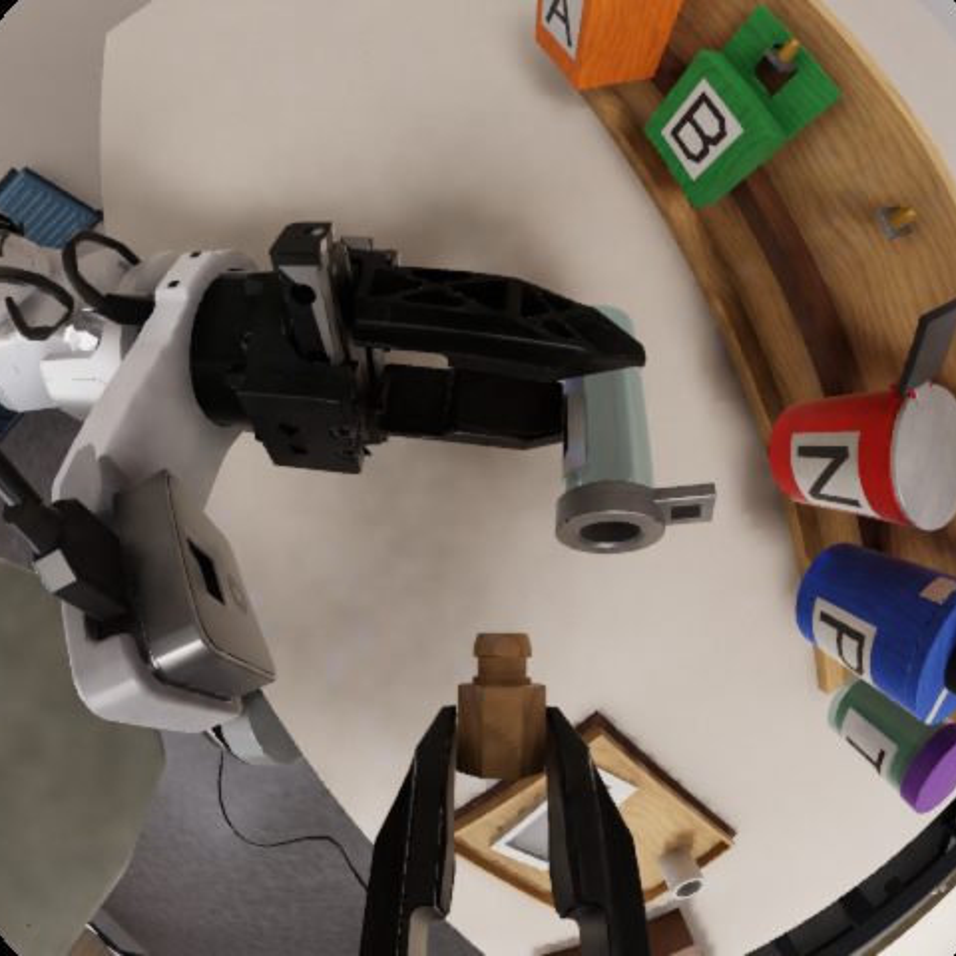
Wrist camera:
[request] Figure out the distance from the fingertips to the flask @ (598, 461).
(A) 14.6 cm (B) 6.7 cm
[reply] (B) 6.7 cm
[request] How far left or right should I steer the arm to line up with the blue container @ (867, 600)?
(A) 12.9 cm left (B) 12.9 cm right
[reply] (B) 12.9 cm right
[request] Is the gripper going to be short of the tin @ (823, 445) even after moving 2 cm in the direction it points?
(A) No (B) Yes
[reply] (B) Yes
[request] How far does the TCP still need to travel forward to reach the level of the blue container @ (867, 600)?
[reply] 1.7 cm
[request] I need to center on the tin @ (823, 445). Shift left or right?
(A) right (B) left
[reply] (A) right
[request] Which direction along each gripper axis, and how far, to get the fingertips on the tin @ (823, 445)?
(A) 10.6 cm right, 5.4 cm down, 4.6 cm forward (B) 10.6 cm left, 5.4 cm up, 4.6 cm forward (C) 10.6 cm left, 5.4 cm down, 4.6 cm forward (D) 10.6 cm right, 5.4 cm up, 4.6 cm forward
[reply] (D) 10.6 cm right, 5.4 cm up, 4.6 cm forward
